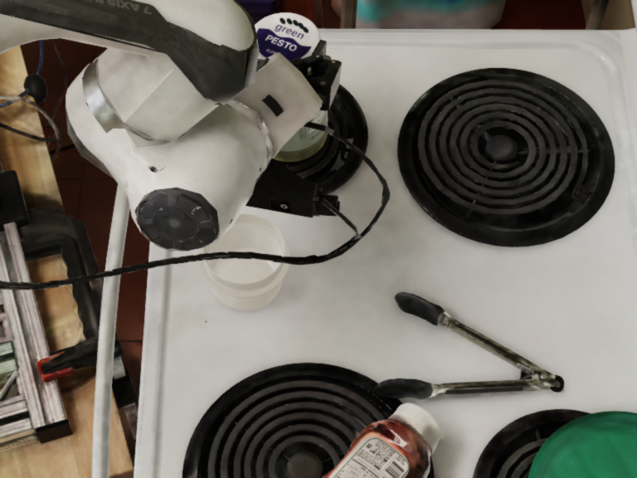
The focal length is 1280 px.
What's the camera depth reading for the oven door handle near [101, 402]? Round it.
1.4 meters.
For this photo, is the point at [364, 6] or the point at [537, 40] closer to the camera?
The point at [537, 40].
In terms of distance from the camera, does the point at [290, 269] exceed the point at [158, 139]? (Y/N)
Y.
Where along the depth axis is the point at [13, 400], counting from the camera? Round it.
1.4 meters.
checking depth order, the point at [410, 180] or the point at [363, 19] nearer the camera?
The point at [410, 180].
